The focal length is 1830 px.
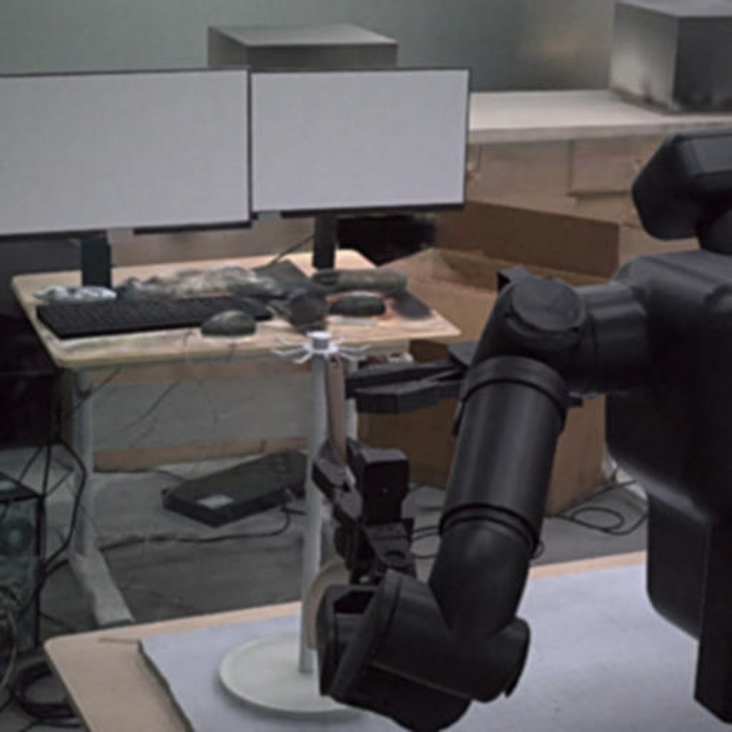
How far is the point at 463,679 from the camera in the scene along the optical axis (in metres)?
1.45

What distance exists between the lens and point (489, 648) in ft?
4.76

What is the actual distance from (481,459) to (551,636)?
0.86m

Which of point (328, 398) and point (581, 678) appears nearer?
point (328, 398)

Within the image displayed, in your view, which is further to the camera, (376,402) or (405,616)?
(376,402)

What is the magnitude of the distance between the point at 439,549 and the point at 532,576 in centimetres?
109.1

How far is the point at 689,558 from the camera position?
5.606 ft

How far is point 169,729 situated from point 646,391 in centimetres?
75.9

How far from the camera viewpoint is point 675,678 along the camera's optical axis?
222.6 centimetres

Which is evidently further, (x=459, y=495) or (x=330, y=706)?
(x=330, y=706)

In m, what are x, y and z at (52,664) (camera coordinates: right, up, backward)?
(-0.387, -0.367, -2.261)

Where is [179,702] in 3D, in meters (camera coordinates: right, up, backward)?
(-0.216, -0.391, -2.128)

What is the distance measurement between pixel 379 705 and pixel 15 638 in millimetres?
2032

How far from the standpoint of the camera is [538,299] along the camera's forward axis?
1617 mm

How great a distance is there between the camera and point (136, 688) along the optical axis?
219.8 centimetres

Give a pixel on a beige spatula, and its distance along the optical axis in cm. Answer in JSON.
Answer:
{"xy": [330, 382], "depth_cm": 200.4}

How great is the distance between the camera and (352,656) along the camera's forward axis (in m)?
1.49

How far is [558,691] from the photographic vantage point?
2184 millimetres
